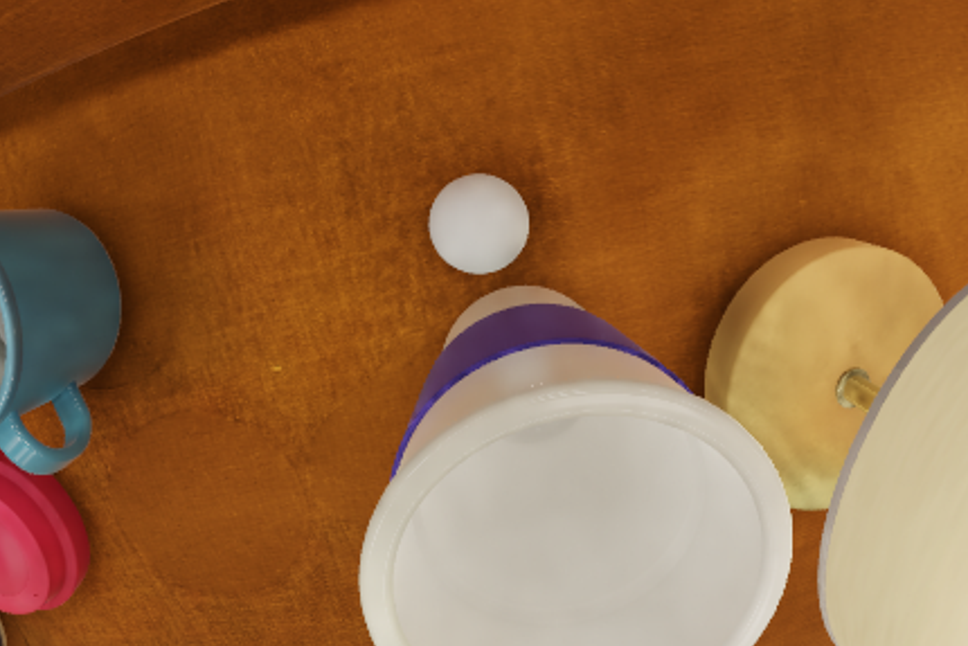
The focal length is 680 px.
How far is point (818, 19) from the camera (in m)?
0.254
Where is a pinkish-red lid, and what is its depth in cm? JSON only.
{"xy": [23, 534], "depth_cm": 26.5}
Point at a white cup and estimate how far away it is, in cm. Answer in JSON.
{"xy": [624, 597], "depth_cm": 17.1}
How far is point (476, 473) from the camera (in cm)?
23.6
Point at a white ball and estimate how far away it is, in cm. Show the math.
Pixel: (482, 205)
Endpoints: (443, 188), (514, 258)
Span in the image = √((514 − 443)² + (258 − 188)²) = 100 px
True span ≈ 3.6 cm
Depth = focal length × true span / span in the image = 680 × 3.6 / 100 = 24.5 cm
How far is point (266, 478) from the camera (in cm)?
29.4
